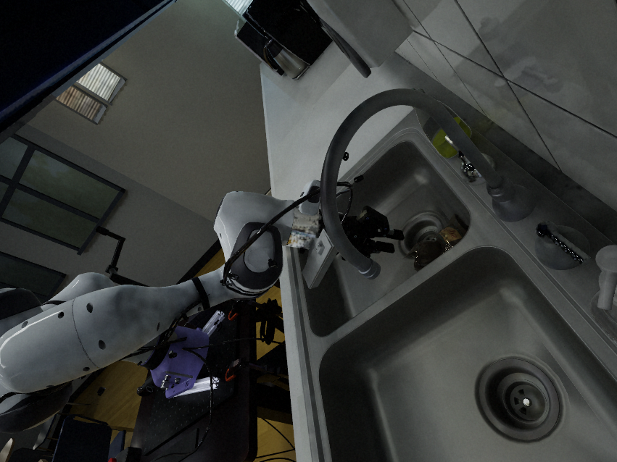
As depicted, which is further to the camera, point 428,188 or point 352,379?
point 428,188

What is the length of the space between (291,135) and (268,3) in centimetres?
58.2

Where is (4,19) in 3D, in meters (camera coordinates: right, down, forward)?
(-0.289, -0.202, 0.318)

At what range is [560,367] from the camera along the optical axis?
49.4 centimetres

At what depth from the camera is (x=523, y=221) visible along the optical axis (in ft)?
1.63

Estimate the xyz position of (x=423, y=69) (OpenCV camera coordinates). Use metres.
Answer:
(0.291, -0.409, 0.835)

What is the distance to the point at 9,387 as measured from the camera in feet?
1.44

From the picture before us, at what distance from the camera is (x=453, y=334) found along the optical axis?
2.076 feet

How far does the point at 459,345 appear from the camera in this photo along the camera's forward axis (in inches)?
24.34

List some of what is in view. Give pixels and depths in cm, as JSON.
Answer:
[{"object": "faucet spout", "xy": [365, 263], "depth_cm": 39.0}, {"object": "faucet handle", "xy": [550, 232], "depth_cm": 40.3}, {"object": "black coffee maker", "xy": [304, 30], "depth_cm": 149.1}, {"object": "dispenser bar", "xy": [365, 72], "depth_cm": 64.3}]

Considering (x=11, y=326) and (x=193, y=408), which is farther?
(x=193, y=408)

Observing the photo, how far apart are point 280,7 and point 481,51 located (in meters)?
1.32

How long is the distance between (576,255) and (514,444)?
1.028 ft

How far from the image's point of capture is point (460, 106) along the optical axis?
0.71m

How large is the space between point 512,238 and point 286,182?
0.82m

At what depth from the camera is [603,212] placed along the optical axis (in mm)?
430

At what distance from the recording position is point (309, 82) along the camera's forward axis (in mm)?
1516

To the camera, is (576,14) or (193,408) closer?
(576,14)
